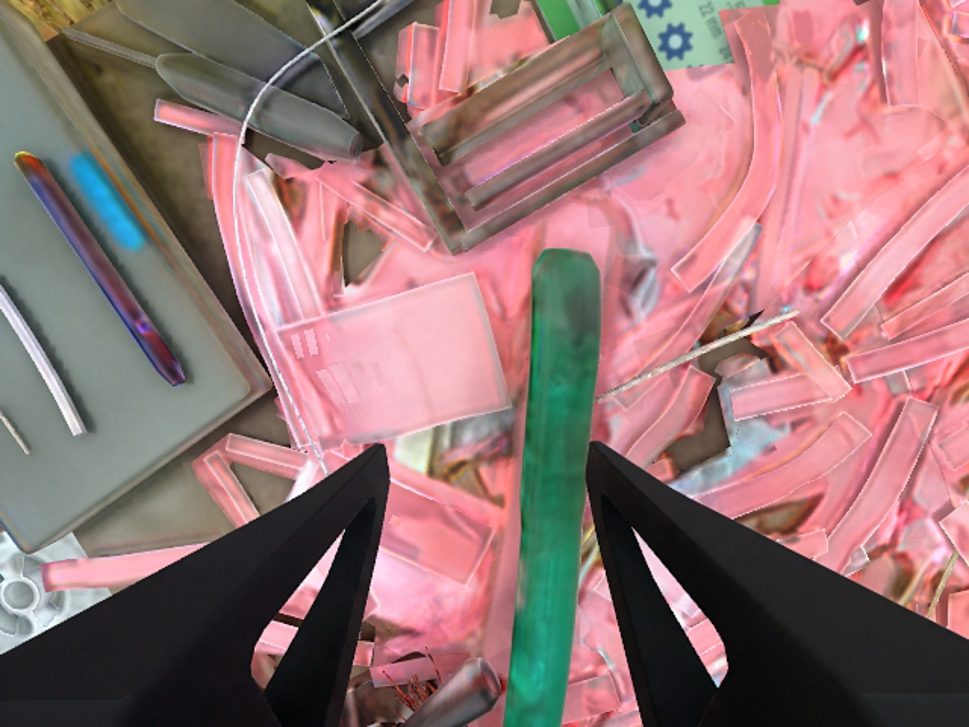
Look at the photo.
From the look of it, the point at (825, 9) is 175 mm from the camera.
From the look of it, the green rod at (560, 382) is 160 mm from the camera.
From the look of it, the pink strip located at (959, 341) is 174 mm from the camera.
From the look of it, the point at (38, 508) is 176 mm from the camera.
